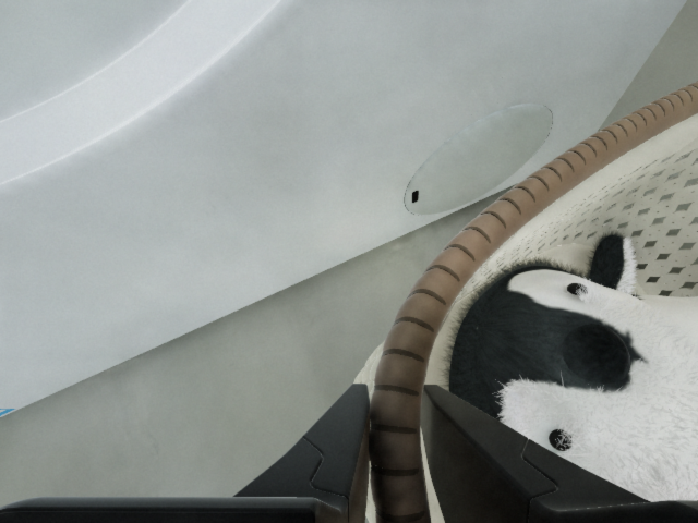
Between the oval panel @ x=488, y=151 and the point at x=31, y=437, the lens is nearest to the oval panel @ x=488, y=151.
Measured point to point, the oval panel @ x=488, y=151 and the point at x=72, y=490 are 16.7 inches apart.
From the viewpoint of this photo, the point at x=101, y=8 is 4.8 inches away.
